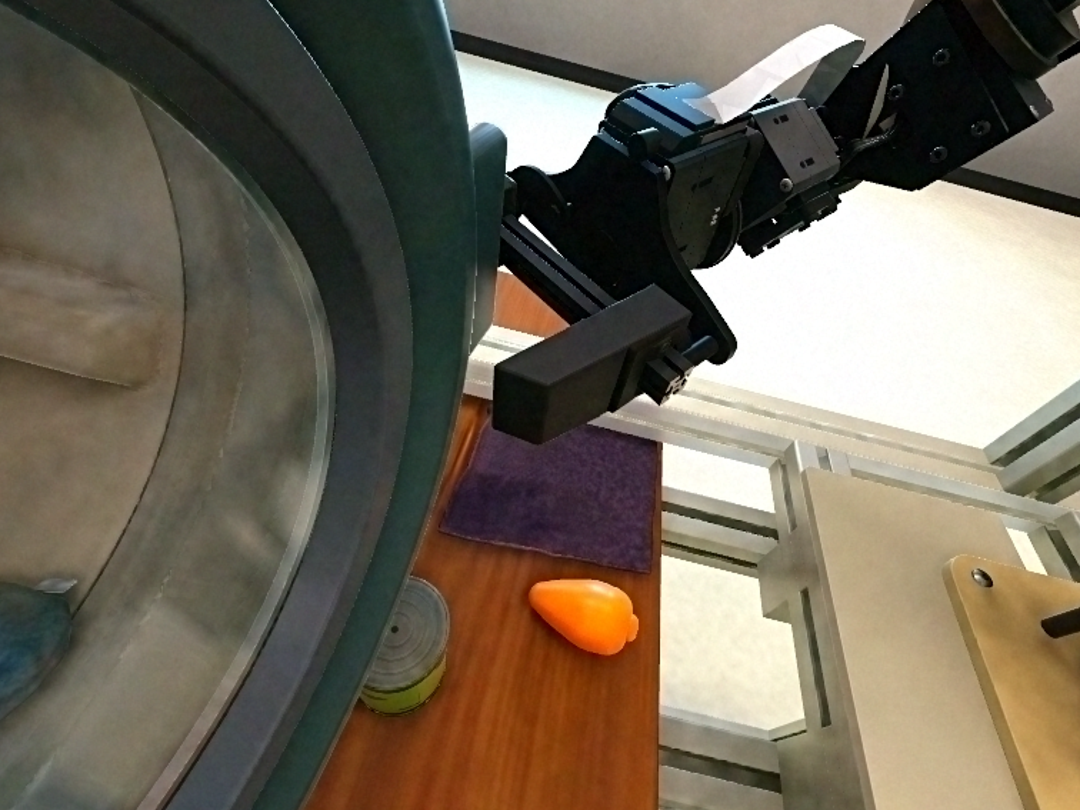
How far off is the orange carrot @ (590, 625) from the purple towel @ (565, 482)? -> 3.8 in
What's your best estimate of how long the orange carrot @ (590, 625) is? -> 1.9 in
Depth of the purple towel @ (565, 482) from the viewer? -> 12.8 in
